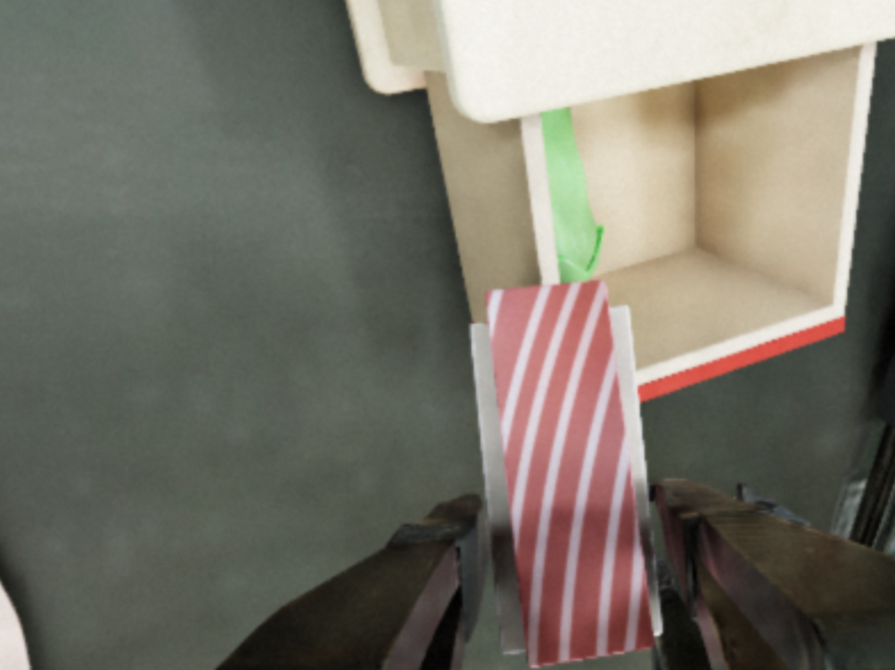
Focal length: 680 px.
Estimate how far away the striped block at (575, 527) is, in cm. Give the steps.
Actual size ~ 7.4 cm
Edge pixels: (547, 285), (591, 658)
Size in pixels = sqrt((591 - 547)**2 + (658 - 285)**2) = 376 px
Depth = focal length * actual size / size in pixels = 680 * 7.4 / 376 = 13.4 cm
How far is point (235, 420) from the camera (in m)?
0.273
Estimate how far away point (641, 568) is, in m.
0.132
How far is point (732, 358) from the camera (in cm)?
23.1
